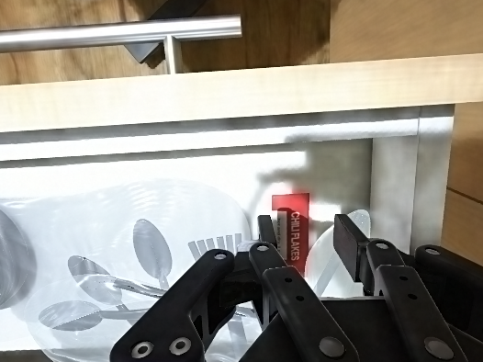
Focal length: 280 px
What's the left-right separation from the fingertips to pixel (x=380, y=235)?
1. 6 cm to the right 2. 6 cm to the left
1. 6 cm to the right
In the direction the fingers point, how far is pixel (x=380, y=235) ahead of the jaws?
1. 7 cm 2. 4 cm 3. 2 cm
3. 2 cm
